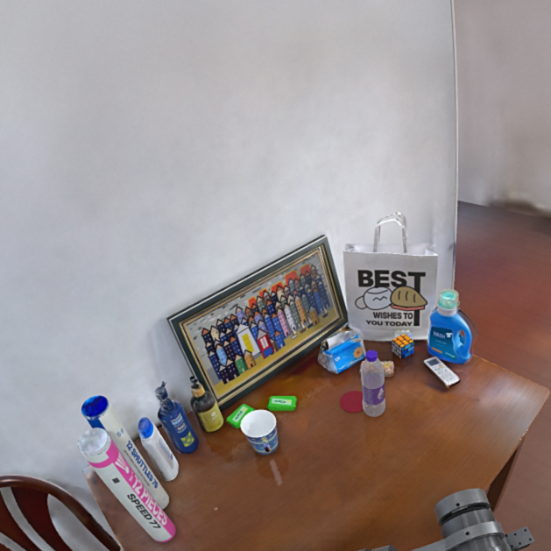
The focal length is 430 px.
- the blue tissue pack at (x=350, y=349)_width: 0.16 m
- the blue tissue pack at (x=350, y=349) depth value: 1.33 m
